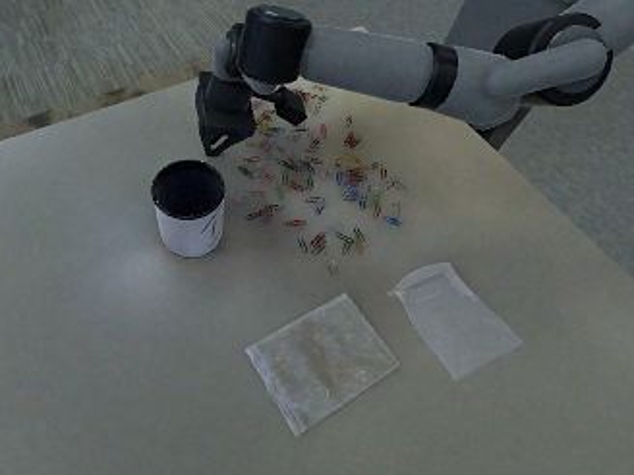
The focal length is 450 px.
Guess how far the translucent plastic bag at pixel (459, 317) is from the lens.
(A) 204.4 centimeters (B) 57.4 centimeters (C) 108.3 centimeters
(B) 57.4 centimeters

What is the depth value of the spot at pixel (499, 66)?
(A) 21.6 centimeters (B) 31.0 centimeters (C) 44.4 centimeters
(C) 44.4 centimeters

Which of the white bin cup at pixel (182, 234) and the spot at pixel (391, 45) is at the greater distance from the camera?
(A) the spot at pixel (391, 45) (B) the white bin cup at pixel (182, 234)
(B) the white bin cup at pixel (182, 234)

distance from camera to the spot at pixel (192, 190)?
(A) 190.6 centimeters (B) 85.2 centimeters (C) 127.4 centimeters (D) 57.0 centimeters
(D) 57.0 centimeters

How far away does the spot at pixel (613, 31) sit from the point where this was shot?
(A) 46.9 centimeters (B) 91.7 centimeters (C) 179.2 centimeters
(A) 46.9 centimeters

Depth comparison between the spot at pixel (507, 132) and the clear plastic zip bag at pixel (329, 352): which is farther?
(A) the clear plastic zip bag at pixel (329, 352) (B) the spot at pixel (507, 132)
(B) the spot at pixel (507, 132)

Does the spot at pixel (428, 91) or the spot at pixel (277, 43) sit farther from the camera?
(A) the spot at pixel (428, 91) (B) the spot at pixel (277, 43)
(A) the spot at pixel (428, 91)

